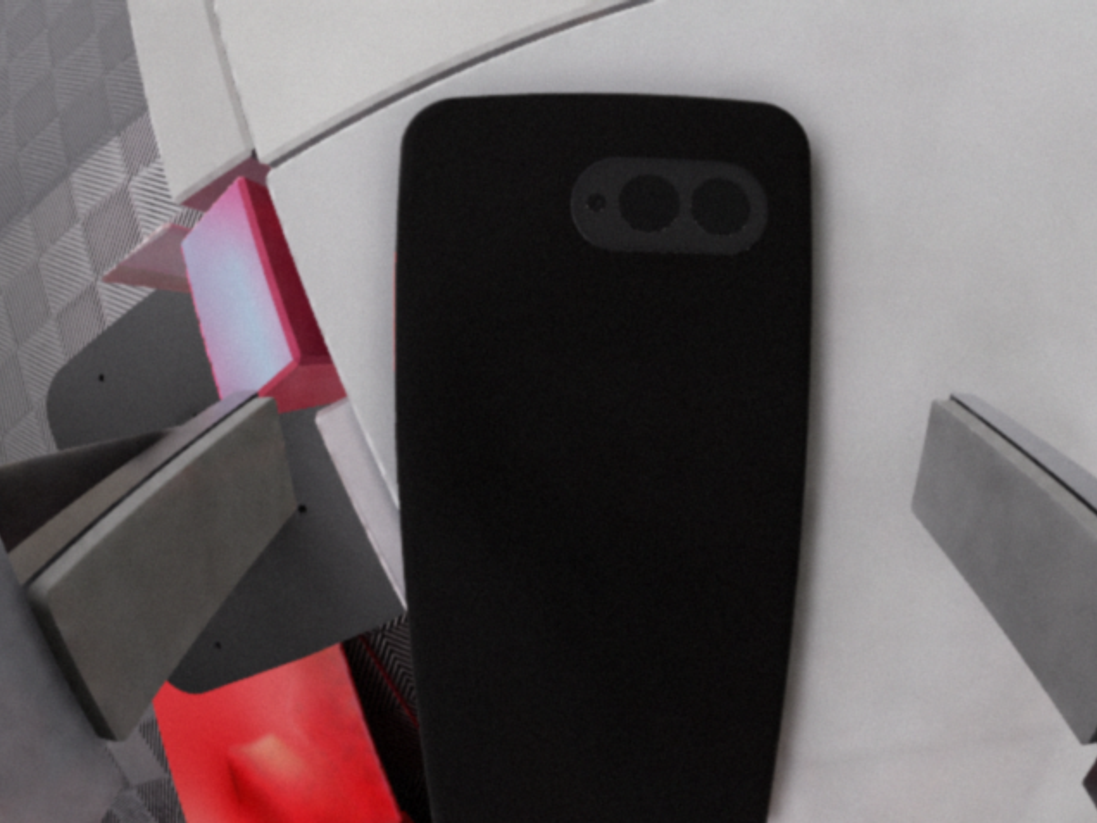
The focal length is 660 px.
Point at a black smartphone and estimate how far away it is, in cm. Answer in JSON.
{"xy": [535, 354], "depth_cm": 11.7}
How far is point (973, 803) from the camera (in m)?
0.153
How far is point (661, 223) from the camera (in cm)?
11.2
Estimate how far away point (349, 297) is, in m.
0.124
